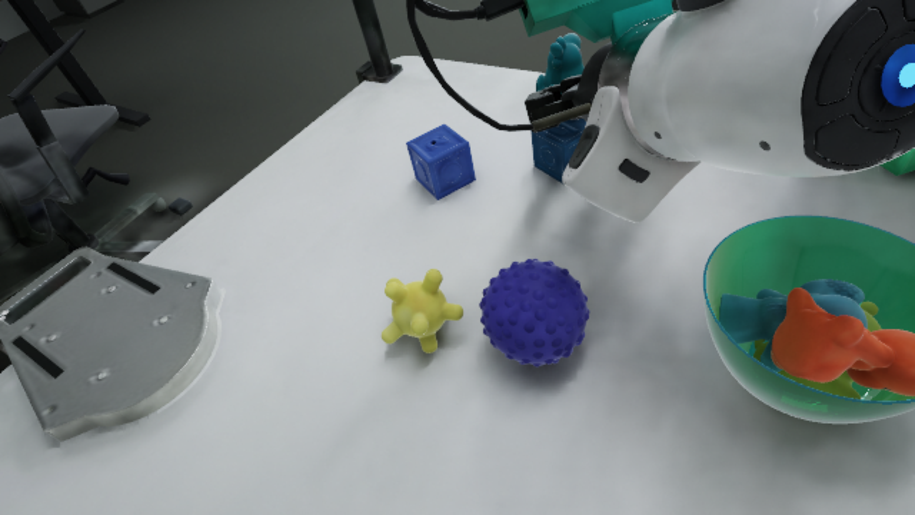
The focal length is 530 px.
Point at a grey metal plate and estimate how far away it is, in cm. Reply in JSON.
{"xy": [123, 362], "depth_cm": 48.8}
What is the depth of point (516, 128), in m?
0.36
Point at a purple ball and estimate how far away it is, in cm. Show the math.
Position in the image: (542, 316)
Opposite edges: (497, 275), (573, 351)
Apparent size = √((573 - 497)² + (351 - 275)²) = 107 px
Physical size ≈ 8.0 cm
Depth = focal length · physical size / apparent size = 530 · 8.0 / 107 = 39.6 cm
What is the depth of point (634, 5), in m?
0.34
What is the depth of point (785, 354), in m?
0.32
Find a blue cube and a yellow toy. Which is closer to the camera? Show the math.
Blue cube: at (448, 149), depth ≈ 57.6 cm
Yellow toy: at (432, 306), depth ≈ 43.4 cm
Comparison: 43.4 < 57.6
Answer: yellow toy
